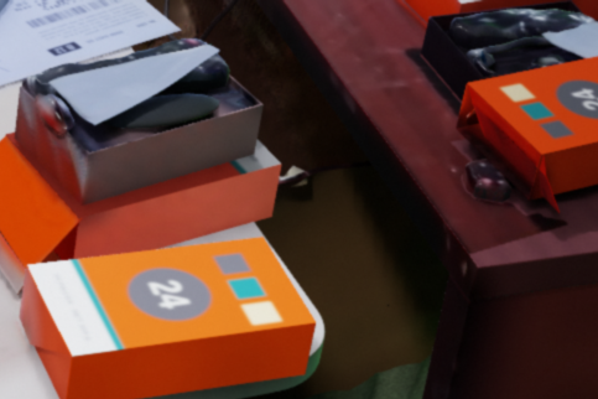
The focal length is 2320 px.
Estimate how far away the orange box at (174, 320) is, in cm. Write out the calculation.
Actual span ≈ 17.9 cm
Endpoints: (27, 339), (304, 304)
Span in the image = sqrt((304 - 27)^2 + (339 - 304)^2) = 279 px
Distance = focal length * actual span / span in the image = 2320 * 17.9 / 279 = 148.8 cm
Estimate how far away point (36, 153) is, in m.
1.56
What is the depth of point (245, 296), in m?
1.49
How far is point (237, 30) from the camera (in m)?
2.47
